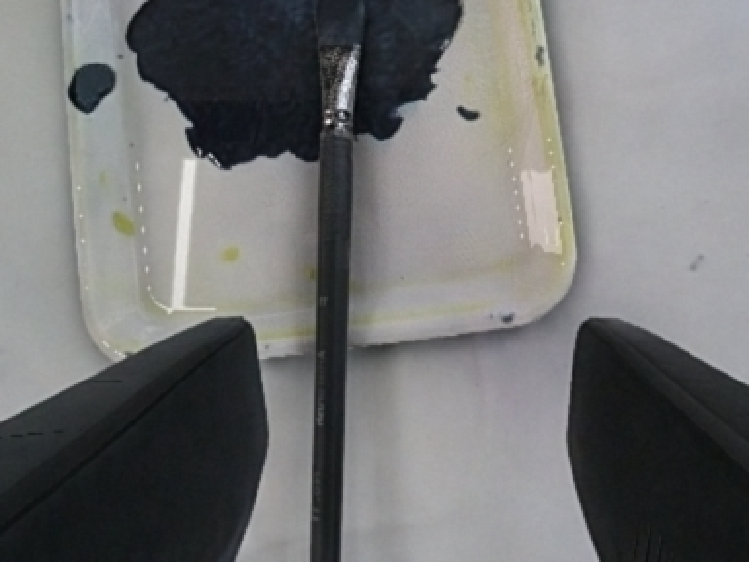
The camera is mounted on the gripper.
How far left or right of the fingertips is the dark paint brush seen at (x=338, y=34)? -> 3.5 centimetres left
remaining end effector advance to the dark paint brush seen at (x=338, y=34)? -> ~16.4 centimetres
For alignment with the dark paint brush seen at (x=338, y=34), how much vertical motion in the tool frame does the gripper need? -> 5.5 centimetres up
